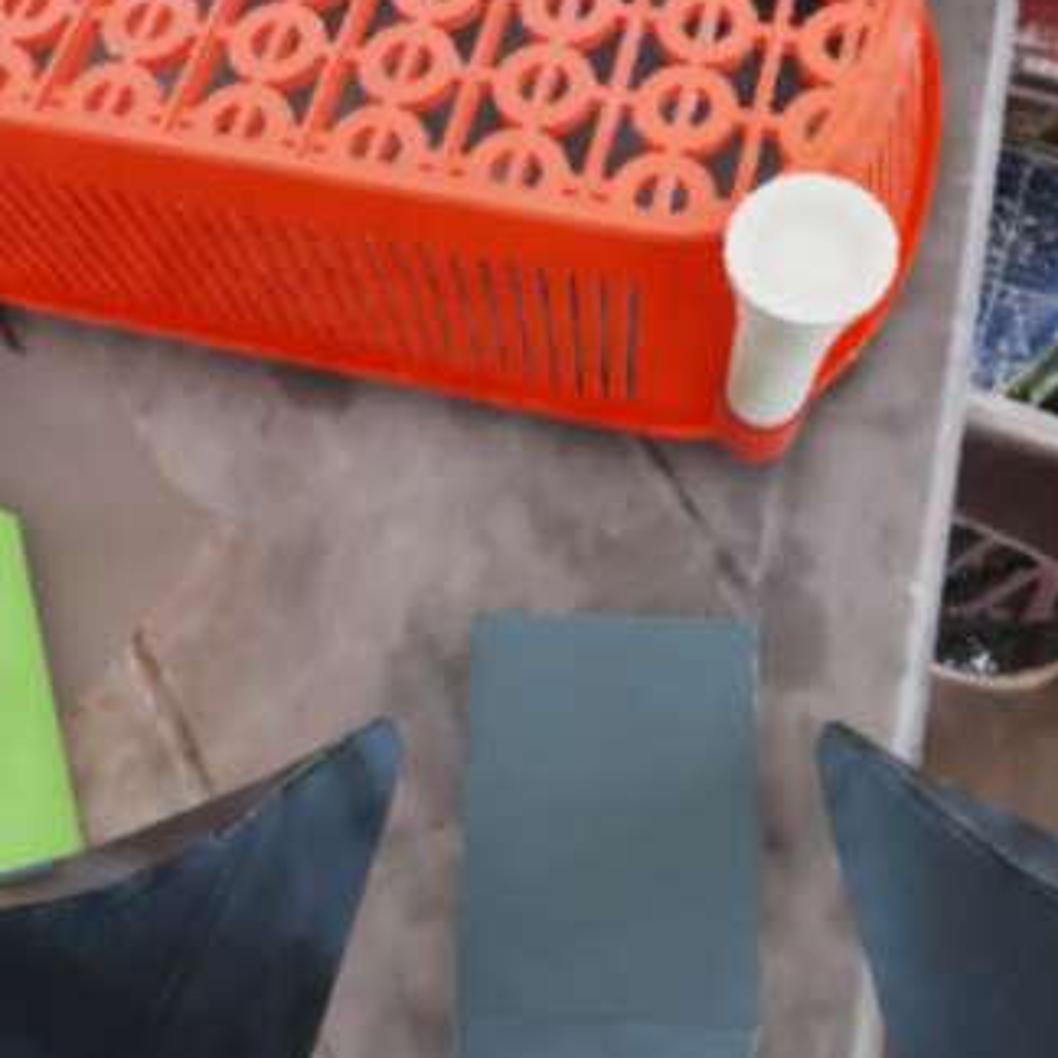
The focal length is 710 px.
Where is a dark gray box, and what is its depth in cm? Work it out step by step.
Position in the image: (644, 821)
Edge pixels: (460, 890), (757, 902)
Span in the image = sqrt((757 - 460)^2 + (902 - 890)^2) = 297 px
True span: about 6.0 cm
Depth = focal length * true span / span in the image = 710 * 6.0 / 297 = 14.3 cm
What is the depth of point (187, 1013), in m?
0.08
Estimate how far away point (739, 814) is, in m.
0.15
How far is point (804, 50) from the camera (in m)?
0.16
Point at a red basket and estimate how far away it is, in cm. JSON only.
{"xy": [795, 311], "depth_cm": 12.9}
